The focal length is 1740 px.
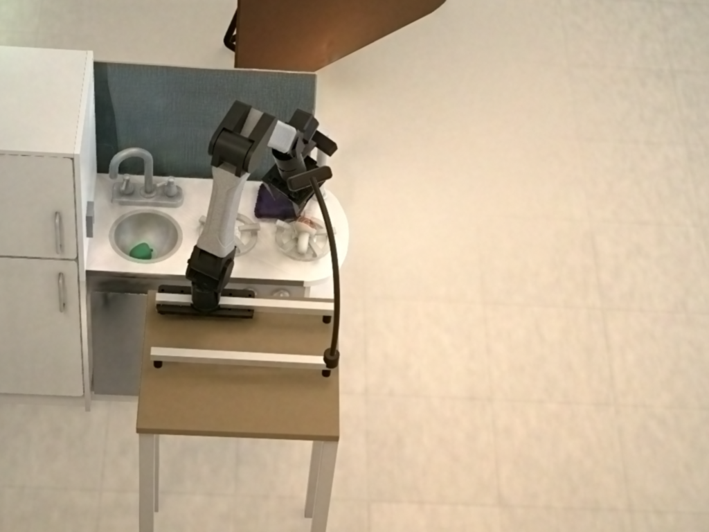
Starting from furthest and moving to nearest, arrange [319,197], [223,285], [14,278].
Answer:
[14,278]
[223,285]
[319,197]

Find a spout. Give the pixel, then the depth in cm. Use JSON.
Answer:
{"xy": [149, 176], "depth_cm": 388.2}

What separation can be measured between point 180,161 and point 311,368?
764 mm

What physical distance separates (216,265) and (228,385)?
24.2 cm

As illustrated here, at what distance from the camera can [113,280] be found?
12.528 ft

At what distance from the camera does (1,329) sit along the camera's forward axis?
12.831ft

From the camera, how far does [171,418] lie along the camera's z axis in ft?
11.237

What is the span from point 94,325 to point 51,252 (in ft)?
0.857

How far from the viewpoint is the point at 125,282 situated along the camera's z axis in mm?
3823

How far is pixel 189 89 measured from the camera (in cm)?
384.1

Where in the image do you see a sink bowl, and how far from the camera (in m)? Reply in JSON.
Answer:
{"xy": [159, 239], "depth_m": 3.924}

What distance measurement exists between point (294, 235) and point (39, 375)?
2.276 feet

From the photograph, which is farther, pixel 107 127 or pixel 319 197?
pixel 107 127

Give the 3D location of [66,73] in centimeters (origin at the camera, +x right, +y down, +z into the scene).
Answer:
(-60.3, -40.4, 364.7)

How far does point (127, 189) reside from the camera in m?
3.907

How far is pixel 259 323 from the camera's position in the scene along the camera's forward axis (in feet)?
11.821

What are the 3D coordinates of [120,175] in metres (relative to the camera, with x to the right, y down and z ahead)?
(-0.535, -0.207, 3.979)

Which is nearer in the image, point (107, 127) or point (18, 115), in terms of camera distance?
point (18, 115)

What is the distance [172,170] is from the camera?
4.058m
